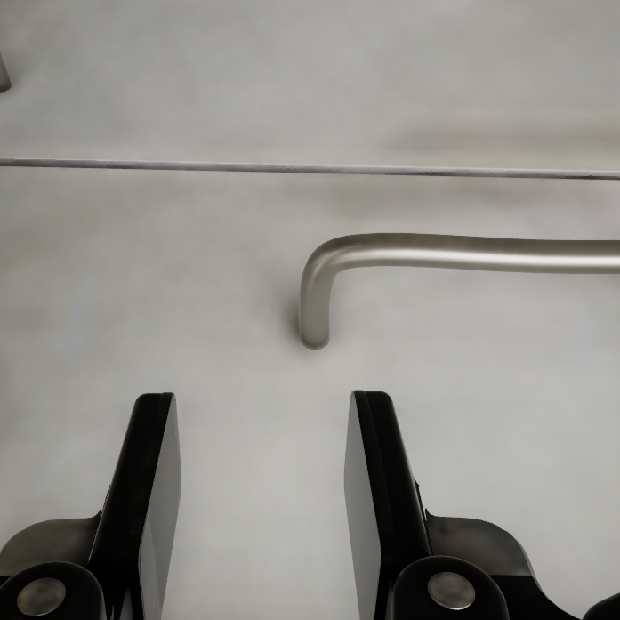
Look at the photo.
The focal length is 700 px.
Report the horizontal and vertical correction that brings the gripper in line with pixel (608, 587). Answer: Right by 7.0 cm, down by 4.2 cm
Please say if pixel (152, 183) is on the left or right of the tool. Answer: Left
Is pixel (404, 284) beyond where the jaws end up after a 20 cm advance along their pointing direction? True or false? Answer: False
Determine if pixel (404, 284) is positioned left of the end effector. True or false? Answer: False
